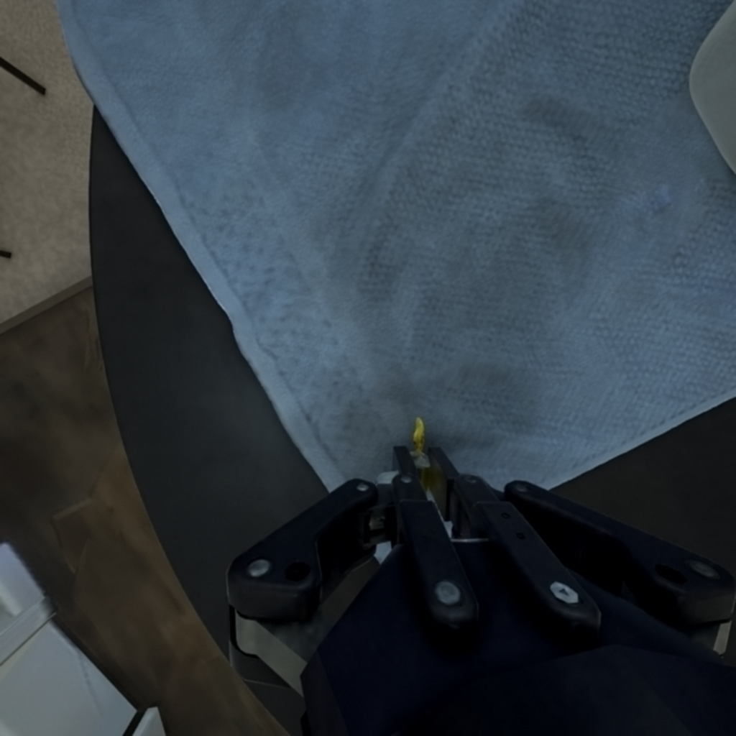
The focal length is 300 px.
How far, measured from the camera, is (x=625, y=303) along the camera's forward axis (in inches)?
7.17

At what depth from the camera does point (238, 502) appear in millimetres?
196

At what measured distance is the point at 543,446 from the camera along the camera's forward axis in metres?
0.189

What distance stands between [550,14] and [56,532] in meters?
1.613

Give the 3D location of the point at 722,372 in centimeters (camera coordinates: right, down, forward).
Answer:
(22.4, 0.3, 18.9)

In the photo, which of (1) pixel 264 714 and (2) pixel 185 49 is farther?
(1) pixel 264 714

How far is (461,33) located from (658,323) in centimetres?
19.8

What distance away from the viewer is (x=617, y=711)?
1.13 inches

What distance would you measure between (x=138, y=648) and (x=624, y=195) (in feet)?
5.649

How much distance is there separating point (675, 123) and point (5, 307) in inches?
58.30

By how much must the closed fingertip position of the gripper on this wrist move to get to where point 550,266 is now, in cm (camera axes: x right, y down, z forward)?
(8.2, -11.4, 1.2)

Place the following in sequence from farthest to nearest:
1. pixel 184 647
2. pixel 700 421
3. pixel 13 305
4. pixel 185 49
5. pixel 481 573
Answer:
pixel 184 647, pixel 13 305, pixel 700 421, pixel 185 49, pixel 481 573

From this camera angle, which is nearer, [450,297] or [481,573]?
[481,573]

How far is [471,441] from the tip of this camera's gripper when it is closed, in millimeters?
43

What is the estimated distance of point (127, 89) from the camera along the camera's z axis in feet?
0.521

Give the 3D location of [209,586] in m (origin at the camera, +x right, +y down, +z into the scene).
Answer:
(-0.108, 0.149, 0.203)

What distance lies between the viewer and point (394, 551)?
0.086 m

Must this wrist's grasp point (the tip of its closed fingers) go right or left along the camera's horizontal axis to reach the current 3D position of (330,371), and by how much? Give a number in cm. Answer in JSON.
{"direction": "left", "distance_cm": 5.0}

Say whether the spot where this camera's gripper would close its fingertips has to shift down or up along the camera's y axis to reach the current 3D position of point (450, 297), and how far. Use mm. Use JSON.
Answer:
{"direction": "up", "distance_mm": 95}

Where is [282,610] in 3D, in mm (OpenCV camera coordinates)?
(-20, 56, 68)

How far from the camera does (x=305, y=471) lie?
0.194 metres

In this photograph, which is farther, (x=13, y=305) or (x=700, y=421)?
(x=13, y=305)

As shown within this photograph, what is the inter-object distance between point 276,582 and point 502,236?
0.635 ft

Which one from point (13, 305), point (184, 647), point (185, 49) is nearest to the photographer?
point (185, 49)

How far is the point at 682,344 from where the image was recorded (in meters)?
0.186

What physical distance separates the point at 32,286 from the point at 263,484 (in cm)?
122.5

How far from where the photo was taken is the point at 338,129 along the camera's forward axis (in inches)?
6.52
